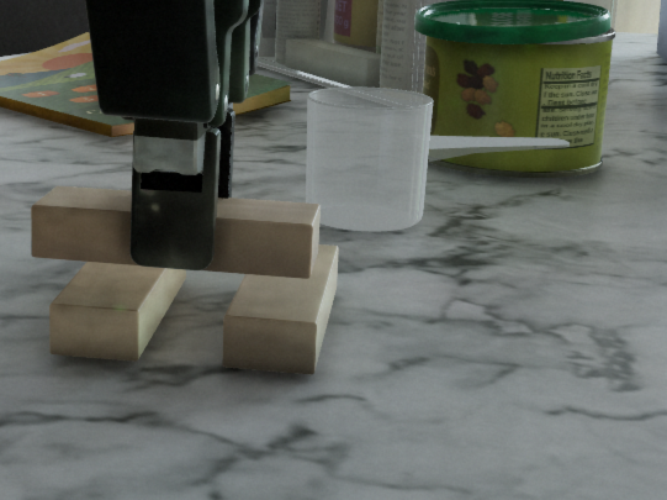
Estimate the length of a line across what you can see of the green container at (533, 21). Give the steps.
Physical size ≈ 8.4 cm
Opposite edges: (414, 21), (609, 21)
Size in the image = 609 − 414 = 195 px
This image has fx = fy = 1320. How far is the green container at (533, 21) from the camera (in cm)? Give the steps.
Distance = focal length × physical size / size in the image = 1320 × 8.4 / 195 = 56.9 cm
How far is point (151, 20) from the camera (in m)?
0.29
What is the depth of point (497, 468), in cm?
29.9
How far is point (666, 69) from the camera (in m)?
0.92
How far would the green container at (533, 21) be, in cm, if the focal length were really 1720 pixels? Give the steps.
Distance = focal length × physical size / size in the image = 1720 × 8.4 / 195 = 74.1 cm
